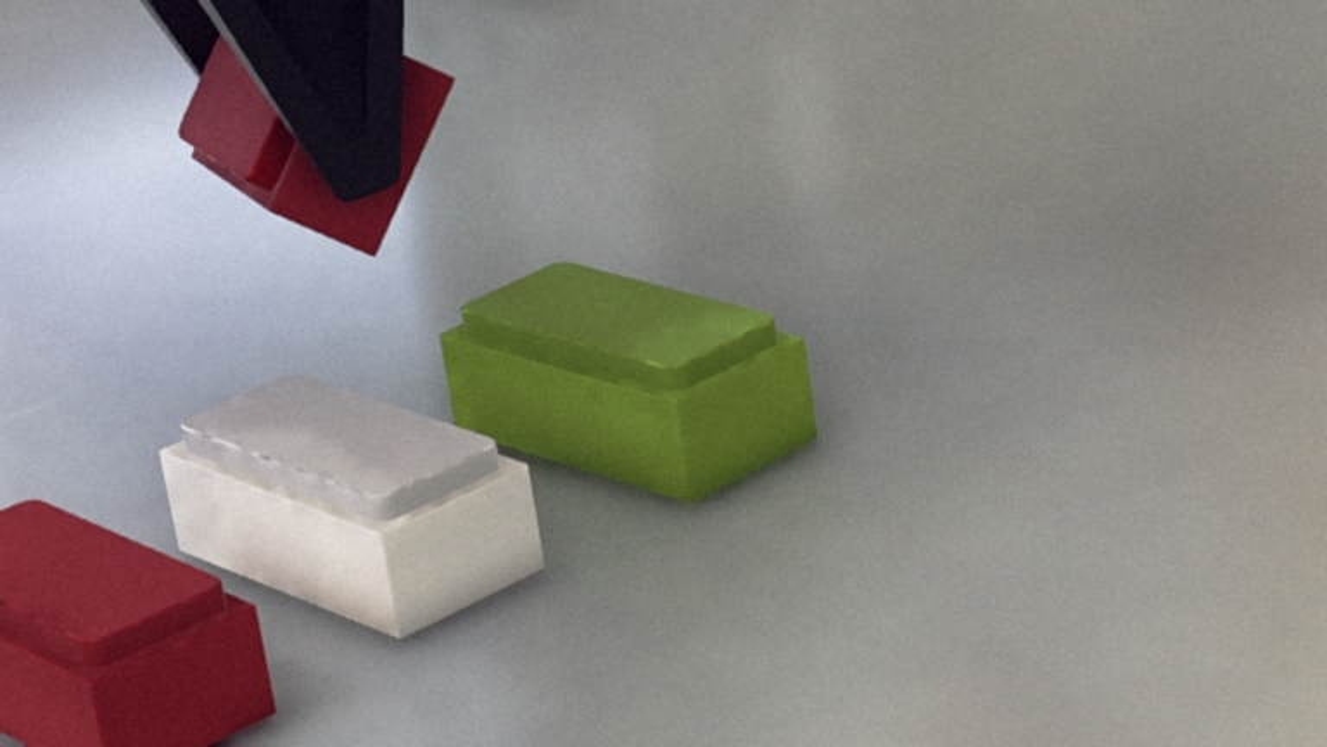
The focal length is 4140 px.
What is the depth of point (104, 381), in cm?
80.9
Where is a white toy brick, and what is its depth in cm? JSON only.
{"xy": [253, 474], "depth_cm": 70.0}
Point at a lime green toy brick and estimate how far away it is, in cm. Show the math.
Location: (650, 395)
Endpoints: (439, 333), (816, 430)
Apparent span = √((816 − 439)² + (430 − 333)²) = 389 px
Actual span ≈ 7.2 cm
Distance from the camera = focal length × actual span ÷ apparent span = 4140 × 7.2 ÷ 389 = 76.6 cm
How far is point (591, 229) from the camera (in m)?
0.850
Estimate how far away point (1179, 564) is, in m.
0.666
